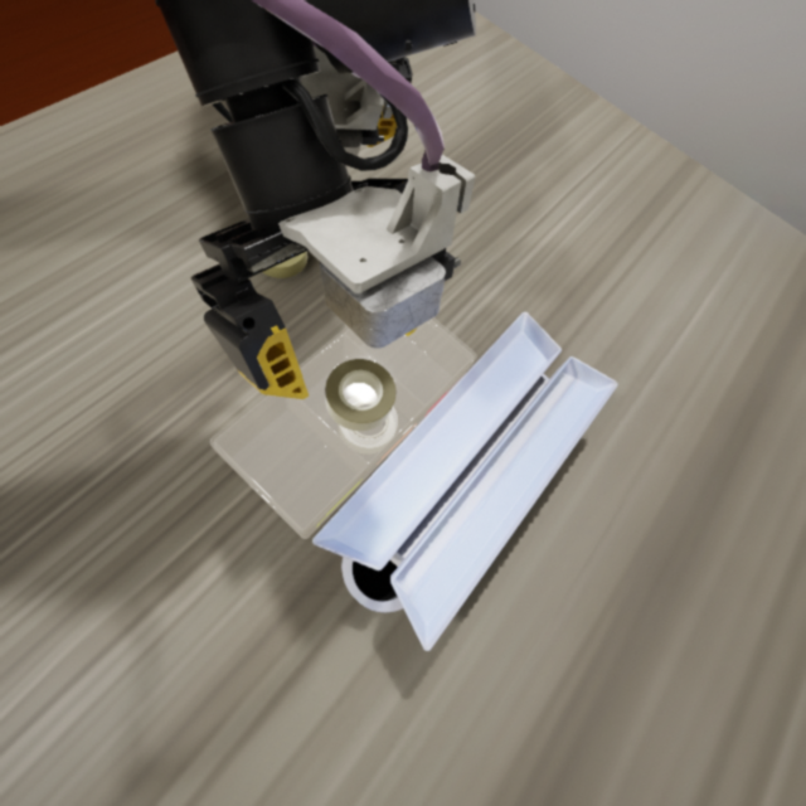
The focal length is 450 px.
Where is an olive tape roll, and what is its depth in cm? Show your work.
Position in the image: (374, 374)
Endpoints: (324, 394), (395, 394)
Size in pixels = 395 − 324 = 71 px
Actual size ≈ 5.4 cm
Depth = focal length × actual size ÷ size in pixels = 450 × 5.4 ÷ 71 = 34.2 cm
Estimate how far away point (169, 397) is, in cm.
39.9
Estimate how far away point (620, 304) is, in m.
0.526
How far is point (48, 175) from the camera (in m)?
0.467
